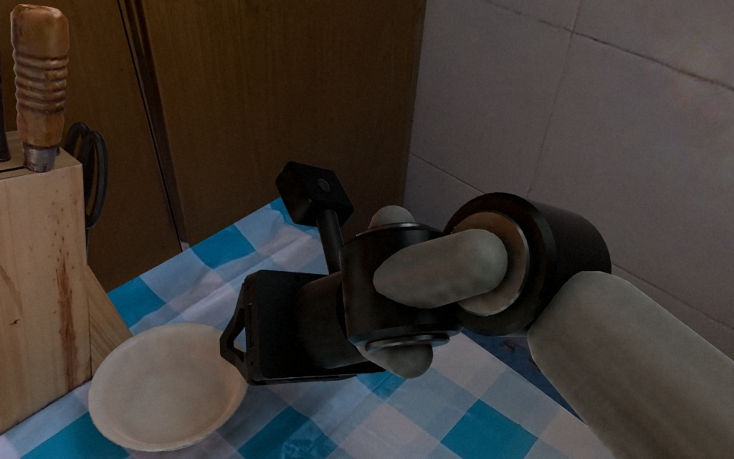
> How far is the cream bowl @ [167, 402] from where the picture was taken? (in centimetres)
48.7 cm.
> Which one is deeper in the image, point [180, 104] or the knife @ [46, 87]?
Point [180, 104].
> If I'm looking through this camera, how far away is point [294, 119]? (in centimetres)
66.8 cm.
